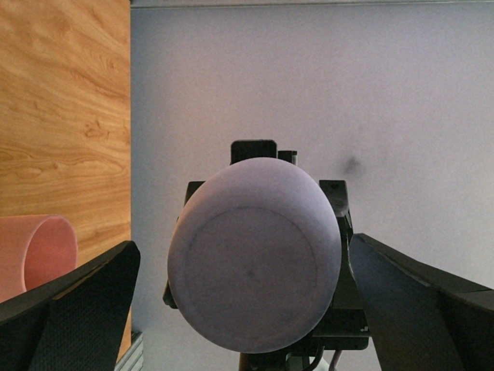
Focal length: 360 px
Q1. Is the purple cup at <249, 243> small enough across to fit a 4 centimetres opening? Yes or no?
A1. No

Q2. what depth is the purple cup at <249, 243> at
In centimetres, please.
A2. 11.2 centimetres.

